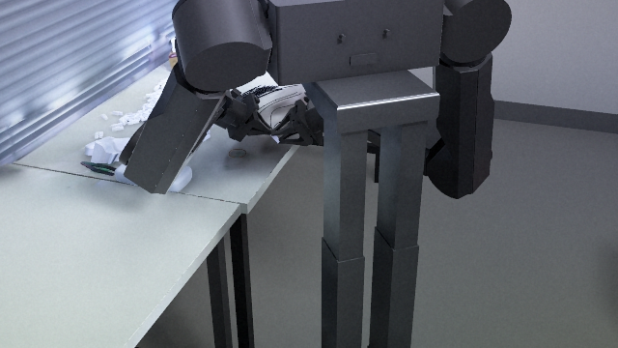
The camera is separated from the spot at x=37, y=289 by 120 cm.
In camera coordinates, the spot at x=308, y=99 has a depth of 164 cm.
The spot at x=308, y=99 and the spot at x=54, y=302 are 75 cm apart.
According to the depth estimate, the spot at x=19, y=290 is 120 cm from the camera.
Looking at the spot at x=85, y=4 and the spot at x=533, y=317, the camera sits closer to the spot at x=85, y=4.
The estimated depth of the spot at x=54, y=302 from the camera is 117 cm.
